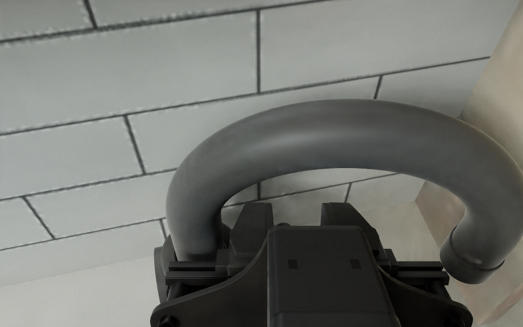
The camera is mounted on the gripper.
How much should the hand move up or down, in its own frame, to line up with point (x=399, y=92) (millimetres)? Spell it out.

Up: fifty-six millimetres.

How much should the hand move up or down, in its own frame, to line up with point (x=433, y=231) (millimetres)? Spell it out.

Down: thirty-two millimetres.

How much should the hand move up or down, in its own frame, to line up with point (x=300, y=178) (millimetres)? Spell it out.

Up: eight millimetres.

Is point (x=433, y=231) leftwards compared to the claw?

Nope.

